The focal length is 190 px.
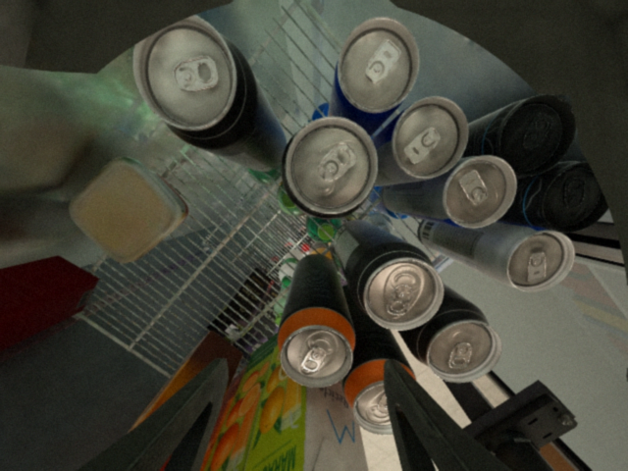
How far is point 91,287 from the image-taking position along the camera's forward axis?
0.291 m

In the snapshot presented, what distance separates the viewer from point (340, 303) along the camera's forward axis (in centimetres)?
16.1

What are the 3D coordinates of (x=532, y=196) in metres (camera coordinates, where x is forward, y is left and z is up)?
(0.149, -0.175, 0.031)

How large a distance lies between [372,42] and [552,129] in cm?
14.5

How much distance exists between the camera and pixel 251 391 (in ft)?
0.760

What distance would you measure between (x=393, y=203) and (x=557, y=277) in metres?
0.143

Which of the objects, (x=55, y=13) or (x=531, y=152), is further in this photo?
(x=531, y=152)

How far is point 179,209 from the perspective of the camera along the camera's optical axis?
0.764 feet

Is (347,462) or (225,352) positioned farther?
(225,352)

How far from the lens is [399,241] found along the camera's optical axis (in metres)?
0.138

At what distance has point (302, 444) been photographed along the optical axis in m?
0.129

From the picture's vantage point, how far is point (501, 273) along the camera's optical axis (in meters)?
0.151

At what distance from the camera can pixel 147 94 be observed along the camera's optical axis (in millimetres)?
103

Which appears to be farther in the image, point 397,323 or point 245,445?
point 245,445

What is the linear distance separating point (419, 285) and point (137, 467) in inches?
5.64

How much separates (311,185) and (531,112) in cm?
16.9

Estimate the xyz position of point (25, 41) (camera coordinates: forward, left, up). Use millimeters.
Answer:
(10, 15, 10)
